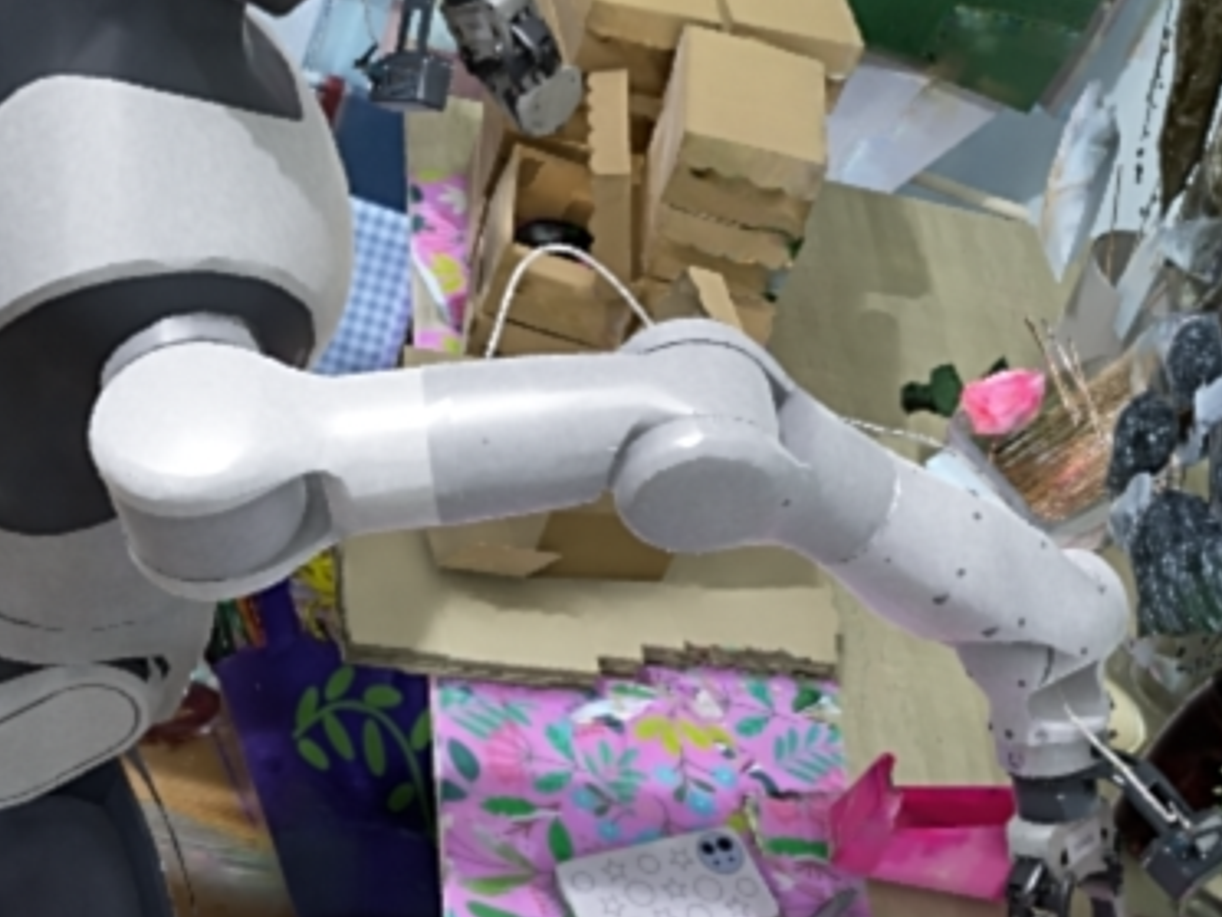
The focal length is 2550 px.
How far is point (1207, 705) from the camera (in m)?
1.855
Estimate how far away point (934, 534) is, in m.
1.552
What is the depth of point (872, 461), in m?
1.525
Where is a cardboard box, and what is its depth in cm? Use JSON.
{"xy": [612, 211], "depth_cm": 192.1}
